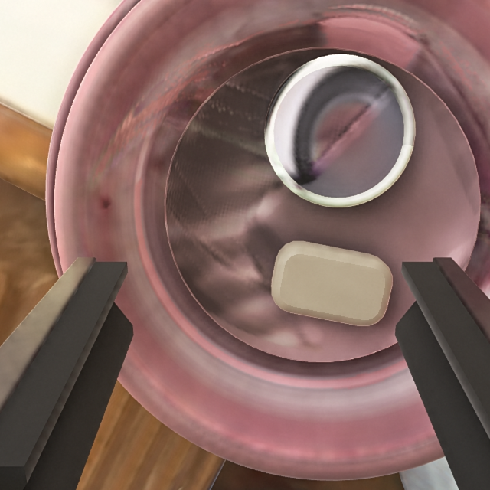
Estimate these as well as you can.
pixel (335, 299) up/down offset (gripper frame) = down: 2.5 centimetres
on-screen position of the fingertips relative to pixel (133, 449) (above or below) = above
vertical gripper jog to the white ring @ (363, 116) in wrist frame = up: 3.3 centimetres
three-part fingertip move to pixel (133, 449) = left: 7.6 centimetres / down: 18.3 centimetres / forward: 14.8 centimetres
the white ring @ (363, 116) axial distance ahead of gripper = 5.7 centimetres
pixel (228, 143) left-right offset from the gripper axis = left: 1.2 centimetres
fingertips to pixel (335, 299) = 5.4 centimetres
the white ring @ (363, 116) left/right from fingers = right: 3.3 centimetres
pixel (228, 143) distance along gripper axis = 6.9 centimetres
